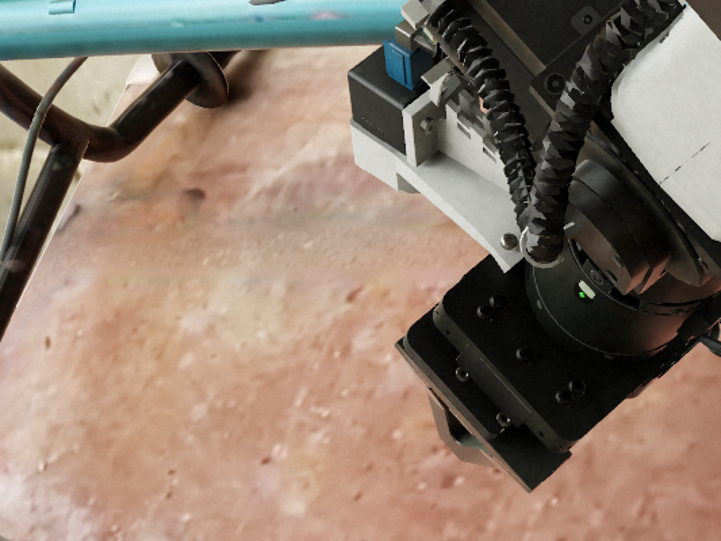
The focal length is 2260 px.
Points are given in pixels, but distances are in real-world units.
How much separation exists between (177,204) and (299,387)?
19.6 cm

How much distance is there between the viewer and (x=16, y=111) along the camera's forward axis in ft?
4.245

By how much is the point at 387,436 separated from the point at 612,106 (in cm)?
64.5

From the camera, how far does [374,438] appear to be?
3.941 feet

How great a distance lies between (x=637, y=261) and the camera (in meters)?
0.598

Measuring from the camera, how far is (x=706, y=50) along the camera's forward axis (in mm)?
493

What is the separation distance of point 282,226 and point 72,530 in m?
0.221

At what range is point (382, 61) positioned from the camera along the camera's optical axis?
2.553 feet

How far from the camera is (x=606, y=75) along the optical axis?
1.831 ft

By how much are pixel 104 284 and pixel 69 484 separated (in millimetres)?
148

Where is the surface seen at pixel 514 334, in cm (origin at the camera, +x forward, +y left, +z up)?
(74.4, -5.1, -2.1)

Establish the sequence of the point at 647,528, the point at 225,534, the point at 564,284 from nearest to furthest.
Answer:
the point at 564,284 < the point at 647,528 < the point at 225,534

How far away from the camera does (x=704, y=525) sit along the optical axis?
1.073 metres

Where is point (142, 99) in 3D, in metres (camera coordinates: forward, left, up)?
(1.394, 0.134, 0.105)

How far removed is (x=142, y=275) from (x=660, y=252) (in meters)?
0.797

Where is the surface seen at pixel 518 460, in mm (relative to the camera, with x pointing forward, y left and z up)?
(756, -53, -64)

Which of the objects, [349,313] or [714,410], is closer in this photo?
[714,410]

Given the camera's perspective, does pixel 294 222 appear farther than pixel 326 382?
Yes

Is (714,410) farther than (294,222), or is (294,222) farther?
(294,222)

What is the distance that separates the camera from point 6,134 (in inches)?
72.72

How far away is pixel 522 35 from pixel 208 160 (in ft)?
2.528

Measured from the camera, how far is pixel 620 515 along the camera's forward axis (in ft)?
3.604

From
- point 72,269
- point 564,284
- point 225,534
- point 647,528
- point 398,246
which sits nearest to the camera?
point 564,284
